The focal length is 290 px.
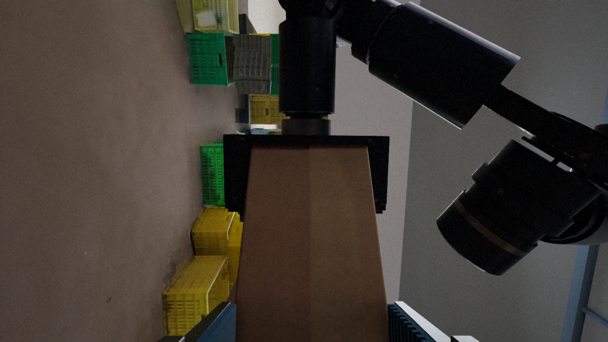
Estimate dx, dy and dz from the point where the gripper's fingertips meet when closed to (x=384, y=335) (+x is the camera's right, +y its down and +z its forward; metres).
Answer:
(0.033, 0.010, 0.008)

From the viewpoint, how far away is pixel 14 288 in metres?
0.78

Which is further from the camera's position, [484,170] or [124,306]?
[124,306]

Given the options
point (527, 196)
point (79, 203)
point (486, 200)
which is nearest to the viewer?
point (527, 196)

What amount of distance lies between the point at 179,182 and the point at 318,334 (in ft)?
6.21

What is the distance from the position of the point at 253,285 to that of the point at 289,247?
1.00 inches

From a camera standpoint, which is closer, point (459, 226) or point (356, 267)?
point (356, 267)

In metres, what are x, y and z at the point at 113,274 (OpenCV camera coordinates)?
(-0.785, 0.427, 1.193)

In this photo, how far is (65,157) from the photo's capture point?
0.95 meters

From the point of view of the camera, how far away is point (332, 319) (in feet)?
0.45

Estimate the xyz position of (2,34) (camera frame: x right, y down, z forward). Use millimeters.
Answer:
(-773, -349, 743)

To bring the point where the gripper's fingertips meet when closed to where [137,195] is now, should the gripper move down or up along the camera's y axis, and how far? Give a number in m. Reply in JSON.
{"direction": "down", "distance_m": 0.050}

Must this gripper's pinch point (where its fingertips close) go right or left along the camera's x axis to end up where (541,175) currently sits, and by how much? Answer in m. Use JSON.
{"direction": "right", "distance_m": 0.180}

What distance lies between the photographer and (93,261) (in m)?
1.08

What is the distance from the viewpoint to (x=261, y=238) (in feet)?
0.51

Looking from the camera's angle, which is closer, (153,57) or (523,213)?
(523,213)

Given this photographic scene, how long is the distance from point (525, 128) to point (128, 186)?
4.699 ft

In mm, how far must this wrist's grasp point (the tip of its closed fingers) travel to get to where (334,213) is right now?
57

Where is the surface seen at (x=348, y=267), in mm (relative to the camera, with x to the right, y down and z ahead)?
(23, 49, 148)

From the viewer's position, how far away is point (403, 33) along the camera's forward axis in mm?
252

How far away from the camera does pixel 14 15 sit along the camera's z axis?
775mm

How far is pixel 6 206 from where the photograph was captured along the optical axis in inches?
29.77

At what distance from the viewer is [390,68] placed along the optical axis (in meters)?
0.27

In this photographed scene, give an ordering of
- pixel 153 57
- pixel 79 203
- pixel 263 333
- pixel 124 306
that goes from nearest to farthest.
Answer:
pixel 263 333 → pixel 79 203 → pixel 124 306 → pixel 153 57

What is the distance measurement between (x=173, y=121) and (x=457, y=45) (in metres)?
1.77

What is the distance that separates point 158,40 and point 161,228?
40.25 inches

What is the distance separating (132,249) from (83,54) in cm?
82.9
